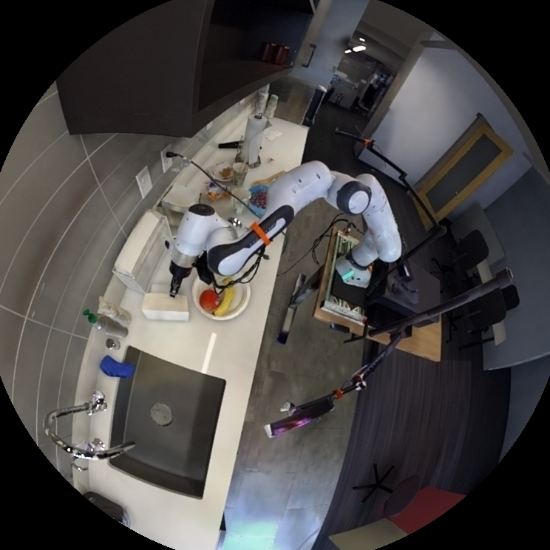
The nearer to the camera, of the spot at pixel (x=227, y=472) and the spot at pixel (x=374, y=151), is the spot at pixel (x=227, y=472).
The nearer to the camera, of the spot at pixel (x=188, y=341) and the clear soap dispenser at pixel (x=112, y=313), is the clear soap dispenser at pixel (x=112, y=313).
The nearer to the camera, of the power cable at pixel (x=184, y=164) and the paper towel roll at pixel (x=248, y=151), is the power cable.
The nearer to the camera, of the spot at pixel (x=169, y=439) and the spot at pixel (x=104, y=406), is the spot at pixel (x=104, y=406).
The nearer to the camera, of the spot at pixel (x=208, y=244) and the spot at pixel (x=166, y=104), is the spot at pixel (x=166, y=104).
The actual distance between the clear soap dispenser at pixel (x=112, y=313) and the power cable at pixel (x=184, y=164) is close to 0.62 meters.
